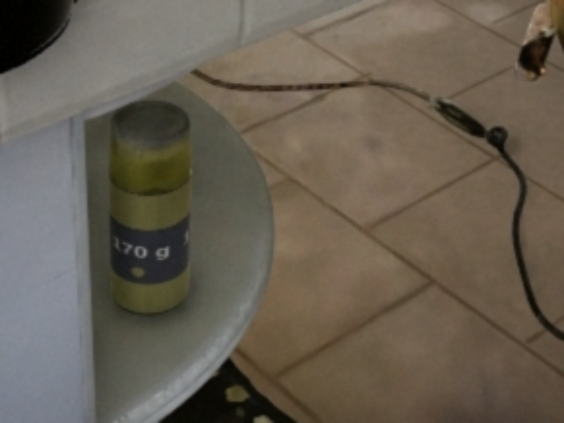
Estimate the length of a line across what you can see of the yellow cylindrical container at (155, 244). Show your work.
Real size: about 5.4 cm
Endpoints: (110, 244), (189, 244)
Size in the image = 189 - 110 = 79 px
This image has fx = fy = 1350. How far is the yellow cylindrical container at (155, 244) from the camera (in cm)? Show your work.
Distance = focal length * real size / size in the image = 1350 * 5.4 / 79 = 92.3 cm
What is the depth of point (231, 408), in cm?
111.1
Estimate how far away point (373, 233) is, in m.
2.00
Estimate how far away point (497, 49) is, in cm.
247.3
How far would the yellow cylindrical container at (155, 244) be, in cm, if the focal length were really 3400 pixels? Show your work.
Distance = focal length * real size / size in the image = 3400 * 5.4 / 79 = 232.4 cm
